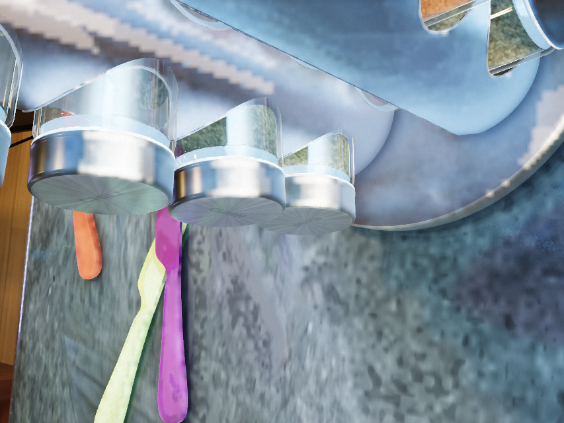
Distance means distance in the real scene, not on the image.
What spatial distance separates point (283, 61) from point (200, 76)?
0.043 meters

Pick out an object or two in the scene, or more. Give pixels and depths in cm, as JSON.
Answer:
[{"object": "pale yellow-green knife", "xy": [133, 348], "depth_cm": 44.7}, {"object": "orange plastic knife", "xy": [89, 236], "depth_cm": 48.4}, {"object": "spice jar", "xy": [250, 162], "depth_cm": 24.5}, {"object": "purple plastic knife", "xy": [170, 392], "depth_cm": 42.3}]

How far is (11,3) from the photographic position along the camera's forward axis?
0.173 meters

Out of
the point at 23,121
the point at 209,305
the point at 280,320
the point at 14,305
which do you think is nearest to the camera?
the point at 280,320

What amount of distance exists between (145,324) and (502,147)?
0.826ft

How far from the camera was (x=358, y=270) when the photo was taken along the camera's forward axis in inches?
14.44

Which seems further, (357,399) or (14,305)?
(14,305)

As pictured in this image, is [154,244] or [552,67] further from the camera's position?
[154,244]

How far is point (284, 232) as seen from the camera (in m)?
0.322

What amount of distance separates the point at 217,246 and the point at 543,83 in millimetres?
211

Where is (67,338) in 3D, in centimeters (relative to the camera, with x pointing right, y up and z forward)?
(-15.3, -9.0, 49.6)

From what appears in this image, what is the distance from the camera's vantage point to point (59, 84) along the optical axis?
0.198 metres

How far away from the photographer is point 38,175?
0.200 metres

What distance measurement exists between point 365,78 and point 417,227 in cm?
11.5

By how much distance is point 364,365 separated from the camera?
35.9 cm

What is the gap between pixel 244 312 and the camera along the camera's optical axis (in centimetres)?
40.7

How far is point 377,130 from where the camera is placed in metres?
0.324

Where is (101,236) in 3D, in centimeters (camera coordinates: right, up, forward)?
(-12.6, -1.8, 48.6)
